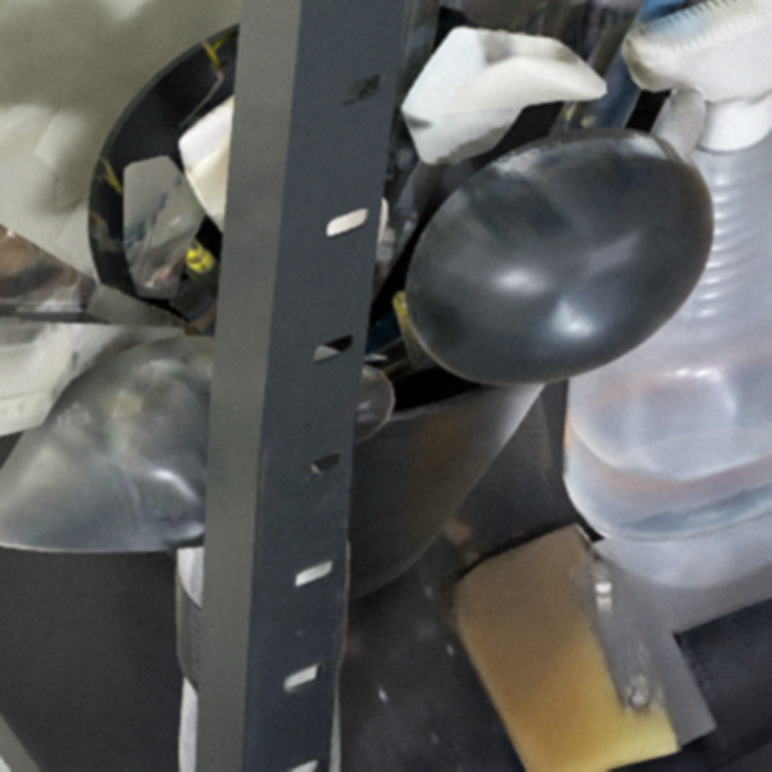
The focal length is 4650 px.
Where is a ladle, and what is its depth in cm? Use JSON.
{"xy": [573, 282], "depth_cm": 131.2}
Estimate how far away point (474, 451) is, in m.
1.444
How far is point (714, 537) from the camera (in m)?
1.562
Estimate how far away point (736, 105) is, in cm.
142.9
